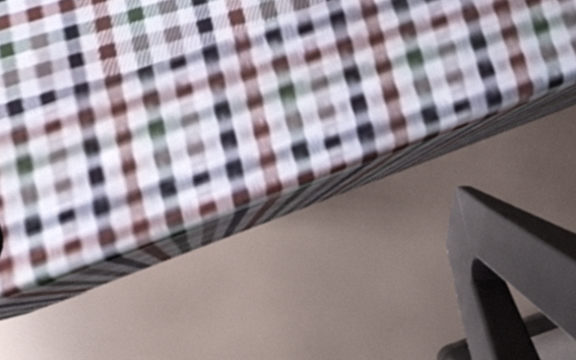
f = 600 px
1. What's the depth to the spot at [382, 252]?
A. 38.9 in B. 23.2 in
A
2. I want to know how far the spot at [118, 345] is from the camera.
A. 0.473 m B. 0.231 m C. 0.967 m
C
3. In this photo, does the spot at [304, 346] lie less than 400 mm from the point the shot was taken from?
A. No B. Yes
A
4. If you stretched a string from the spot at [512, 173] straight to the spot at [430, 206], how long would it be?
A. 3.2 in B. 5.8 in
B
